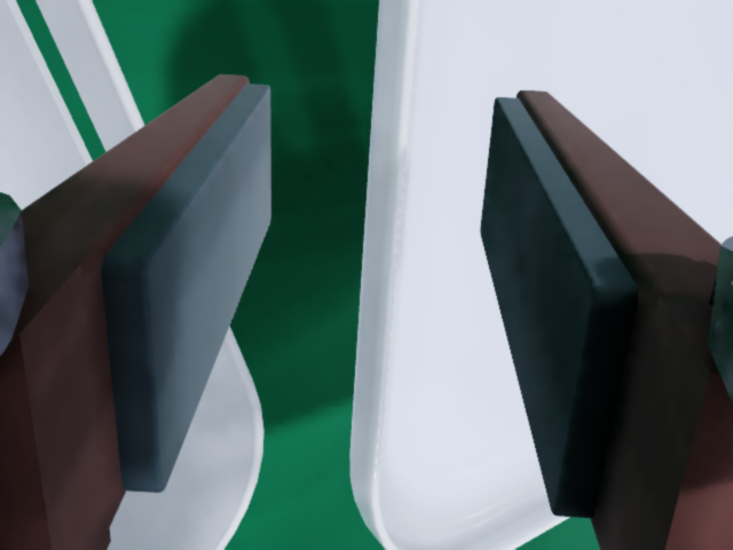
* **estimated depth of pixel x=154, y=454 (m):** 0.06
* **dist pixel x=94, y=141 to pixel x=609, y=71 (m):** 0.25
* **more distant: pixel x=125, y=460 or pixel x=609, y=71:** pixel x=609, y=71
